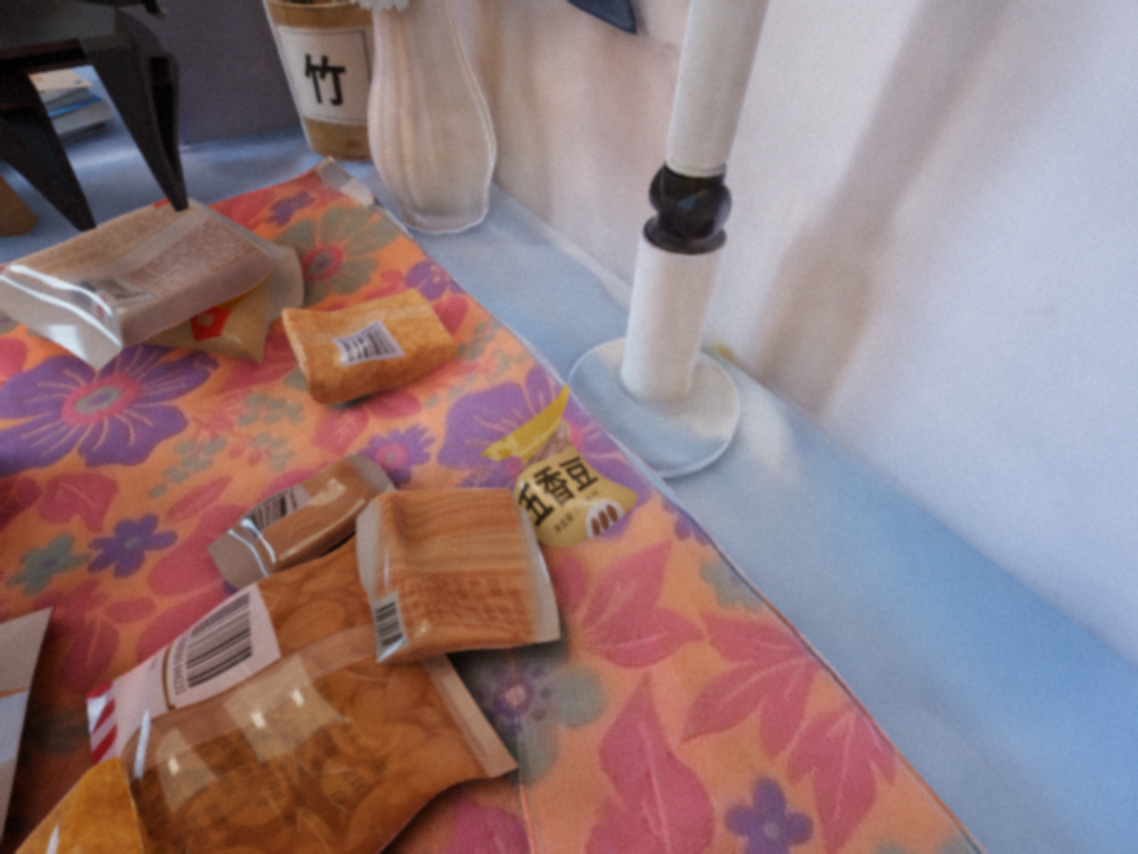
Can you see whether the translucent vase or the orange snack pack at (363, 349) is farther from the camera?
The translucent vase
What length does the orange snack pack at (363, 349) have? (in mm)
Approximately 83 millimeters
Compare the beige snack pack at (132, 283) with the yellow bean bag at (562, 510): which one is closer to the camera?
The yellow bean bag
